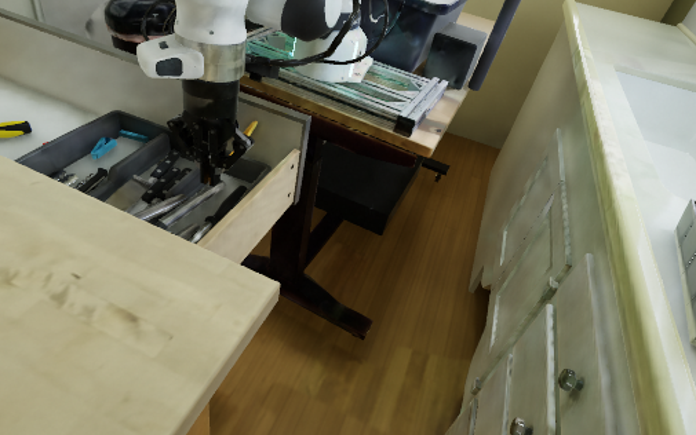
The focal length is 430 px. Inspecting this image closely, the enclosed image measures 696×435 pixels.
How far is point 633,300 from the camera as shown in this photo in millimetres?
479

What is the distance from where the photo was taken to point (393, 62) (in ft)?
3.644

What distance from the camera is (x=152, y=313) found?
1.119 feet

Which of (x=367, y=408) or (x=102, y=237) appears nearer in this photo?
(x=102, y=237)

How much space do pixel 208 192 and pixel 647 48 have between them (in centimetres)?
147.2

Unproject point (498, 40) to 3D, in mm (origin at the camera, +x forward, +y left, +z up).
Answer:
(1065, -364, 431)

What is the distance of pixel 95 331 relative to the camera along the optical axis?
320 mm

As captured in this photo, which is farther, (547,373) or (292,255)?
(292,255)

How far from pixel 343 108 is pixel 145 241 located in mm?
614

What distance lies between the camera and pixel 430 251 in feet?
5.998

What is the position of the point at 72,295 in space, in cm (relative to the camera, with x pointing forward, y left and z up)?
(33.8, 22.6, -6.4)

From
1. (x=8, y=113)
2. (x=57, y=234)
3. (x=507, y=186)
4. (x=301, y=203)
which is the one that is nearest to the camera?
(x=57, y=234)

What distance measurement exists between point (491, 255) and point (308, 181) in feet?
2.532

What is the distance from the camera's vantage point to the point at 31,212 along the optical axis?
394 millimetres

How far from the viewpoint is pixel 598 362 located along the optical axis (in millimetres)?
544

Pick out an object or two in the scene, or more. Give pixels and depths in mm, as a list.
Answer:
- cabinet door (542, 249): 973 mm
- metal utensil (185, 207): 669 mm

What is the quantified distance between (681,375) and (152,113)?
872 millimetres

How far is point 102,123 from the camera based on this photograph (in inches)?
30.76
